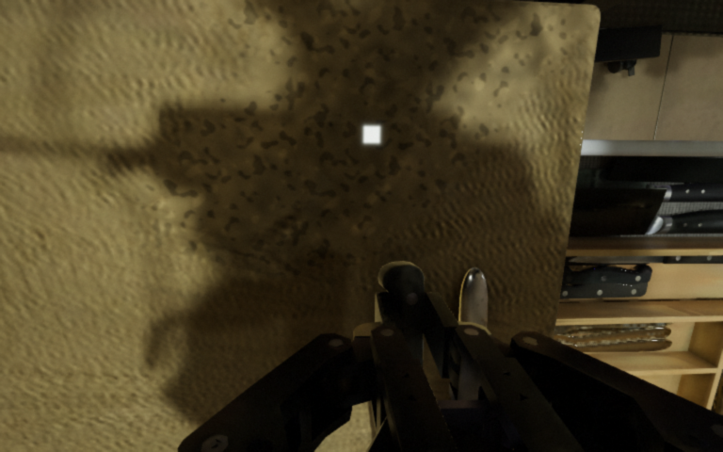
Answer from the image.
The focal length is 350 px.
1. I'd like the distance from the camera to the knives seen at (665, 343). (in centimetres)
38.1
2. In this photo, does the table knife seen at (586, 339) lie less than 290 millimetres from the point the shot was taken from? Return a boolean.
false
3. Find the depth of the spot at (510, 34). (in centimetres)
17.5
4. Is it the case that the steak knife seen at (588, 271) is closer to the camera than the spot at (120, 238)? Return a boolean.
false
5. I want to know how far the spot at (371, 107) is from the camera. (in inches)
7.0
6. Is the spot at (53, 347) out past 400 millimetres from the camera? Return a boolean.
false
